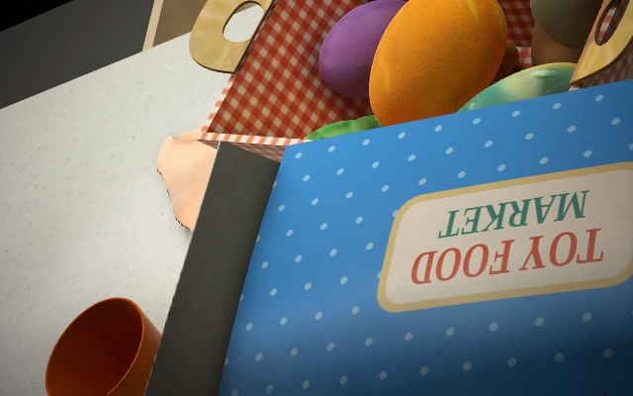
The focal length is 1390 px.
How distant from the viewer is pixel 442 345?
0.565 meters

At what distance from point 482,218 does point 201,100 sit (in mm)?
535

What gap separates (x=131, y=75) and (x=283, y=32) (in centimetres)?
28.3

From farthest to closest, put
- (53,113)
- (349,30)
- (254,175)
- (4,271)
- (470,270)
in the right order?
(53,113) > (4,271) > (349,30) > (254,175) > (470,270)

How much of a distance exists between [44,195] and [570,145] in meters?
0.647

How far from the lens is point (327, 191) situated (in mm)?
659

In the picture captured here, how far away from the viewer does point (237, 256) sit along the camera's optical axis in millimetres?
659

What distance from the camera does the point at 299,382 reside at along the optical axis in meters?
0.600

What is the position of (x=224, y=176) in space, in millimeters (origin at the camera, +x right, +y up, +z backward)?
(-45, 10, -669)

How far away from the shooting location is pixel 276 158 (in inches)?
34.05

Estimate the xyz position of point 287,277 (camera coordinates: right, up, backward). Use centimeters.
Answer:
(-1.3, -3.7, -63.8)

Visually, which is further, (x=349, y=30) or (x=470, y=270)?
(x=349, y=30)

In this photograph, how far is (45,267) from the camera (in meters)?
1.086

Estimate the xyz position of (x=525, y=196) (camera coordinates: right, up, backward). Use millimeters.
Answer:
(88, 1, -584)

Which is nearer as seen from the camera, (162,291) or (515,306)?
(515,306)

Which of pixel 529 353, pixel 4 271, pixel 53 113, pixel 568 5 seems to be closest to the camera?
pixel 529 353

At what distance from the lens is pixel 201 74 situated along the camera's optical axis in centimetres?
111.3

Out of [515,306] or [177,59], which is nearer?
[515,306]

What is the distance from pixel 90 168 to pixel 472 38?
0.418 metres

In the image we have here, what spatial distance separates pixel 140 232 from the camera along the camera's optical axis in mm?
1040

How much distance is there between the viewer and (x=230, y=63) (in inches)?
35.50

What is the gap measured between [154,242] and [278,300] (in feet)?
1.325

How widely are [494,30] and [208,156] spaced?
0.873 ft
